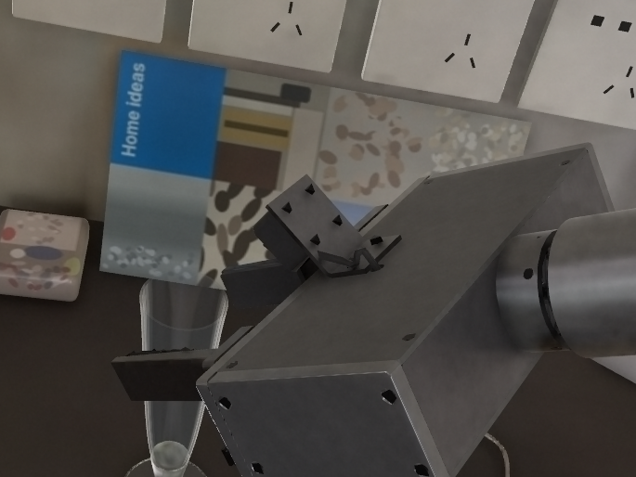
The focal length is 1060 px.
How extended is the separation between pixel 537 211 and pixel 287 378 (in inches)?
4.50

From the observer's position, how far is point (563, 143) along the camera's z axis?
653 mm

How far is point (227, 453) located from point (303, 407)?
0.050m

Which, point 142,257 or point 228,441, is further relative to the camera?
point 142,257

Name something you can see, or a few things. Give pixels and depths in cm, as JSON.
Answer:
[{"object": "small colourful box", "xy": [42, 253], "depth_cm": 63.2}]

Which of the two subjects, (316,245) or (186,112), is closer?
(316,245)

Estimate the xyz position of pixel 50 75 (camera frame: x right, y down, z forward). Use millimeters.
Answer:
(-158, -96, 630)

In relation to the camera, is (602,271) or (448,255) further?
(448,255)

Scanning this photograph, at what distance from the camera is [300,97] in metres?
0.629

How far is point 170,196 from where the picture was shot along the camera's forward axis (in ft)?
2.117

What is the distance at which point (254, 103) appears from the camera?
0.629 m

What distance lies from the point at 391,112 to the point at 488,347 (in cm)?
31.1

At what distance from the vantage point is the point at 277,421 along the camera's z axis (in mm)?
341

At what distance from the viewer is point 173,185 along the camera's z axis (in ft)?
2.109

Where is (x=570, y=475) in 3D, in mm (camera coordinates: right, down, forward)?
(144, 136, 605)

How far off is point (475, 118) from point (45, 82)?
25.7 centimetres

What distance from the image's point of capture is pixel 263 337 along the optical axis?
0.368m

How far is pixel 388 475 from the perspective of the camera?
1.062 feet
